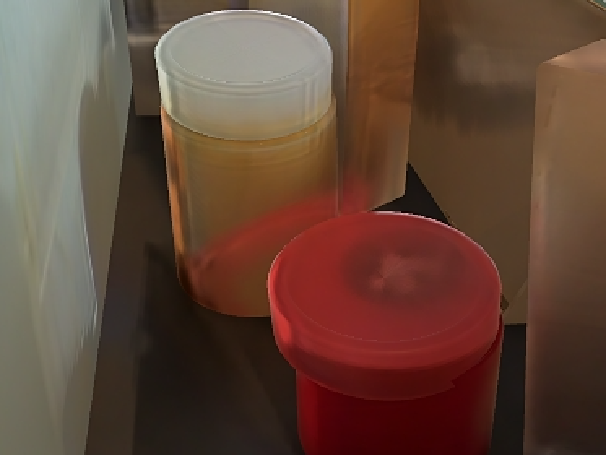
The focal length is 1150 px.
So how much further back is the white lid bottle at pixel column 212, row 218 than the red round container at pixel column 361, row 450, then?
2.8 in.
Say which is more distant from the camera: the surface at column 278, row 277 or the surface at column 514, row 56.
My answer is the surface at column 514, row 56.
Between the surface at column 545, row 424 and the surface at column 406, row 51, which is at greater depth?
The surface at column 406, row 51, I'd say.
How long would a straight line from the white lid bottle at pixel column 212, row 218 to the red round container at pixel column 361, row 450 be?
Looks like 4.8 in.
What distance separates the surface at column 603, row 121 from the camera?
That's 13.5 in.
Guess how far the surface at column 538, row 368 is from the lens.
It's roughly 15.3 in from the lens.
